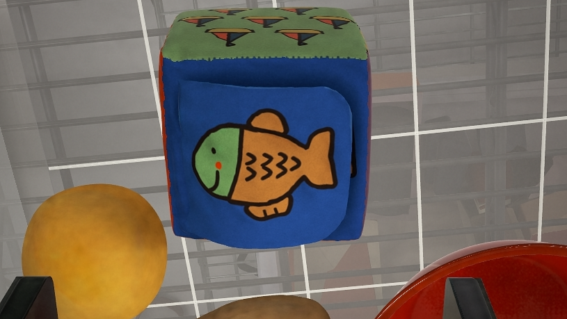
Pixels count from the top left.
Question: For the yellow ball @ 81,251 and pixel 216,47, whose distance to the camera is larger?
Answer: the yellow ball @ 81,251

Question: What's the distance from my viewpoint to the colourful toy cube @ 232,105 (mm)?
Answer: 284 millimetres

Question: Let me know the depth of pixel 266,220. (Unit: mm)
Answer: 298 millimetres

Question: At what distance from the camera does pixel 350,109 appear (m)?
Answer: 0.292 metres

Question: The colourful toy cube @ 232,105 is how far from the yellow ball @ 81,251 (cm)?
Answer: 10.9 centimetres

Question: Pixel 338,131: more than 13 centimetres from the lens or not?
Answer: yes

